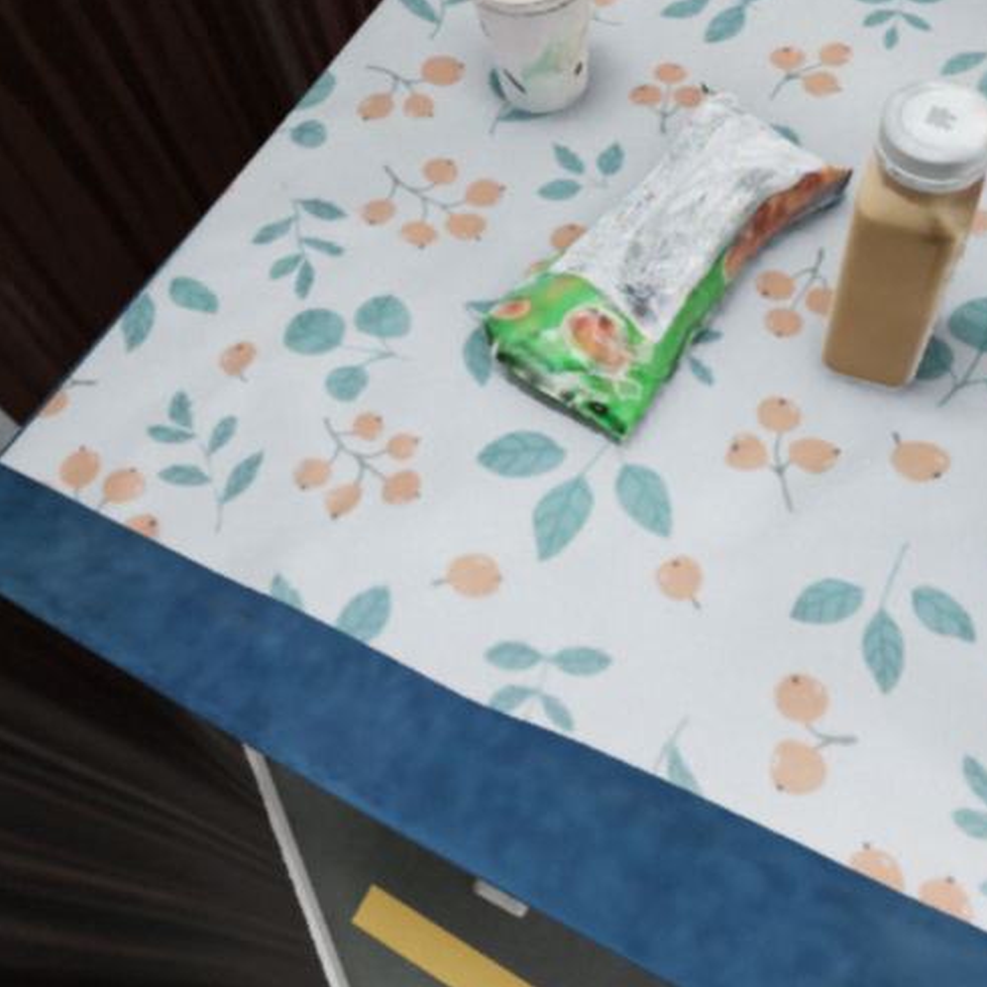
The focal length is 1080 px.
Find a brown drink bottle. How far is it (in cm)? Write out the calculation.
Location: (868, 309)
Opposite edges: (842, 253), (950, 284)
Size in pixels = √((950 − 842)² + (284 − 253)²) = 112 px
True size ≈ 4.8 cm
Distance from the camera = focal length × true size / size in pixels = 1080 × 4.8 / 112 = 46.3 cm
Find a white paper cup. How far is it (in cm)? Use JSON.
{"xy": [533, 73], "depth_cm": 61.6}
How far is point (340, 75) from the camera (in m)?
0.671
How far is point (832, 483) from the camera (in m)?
0.519
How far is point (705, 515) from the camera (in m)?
0.516
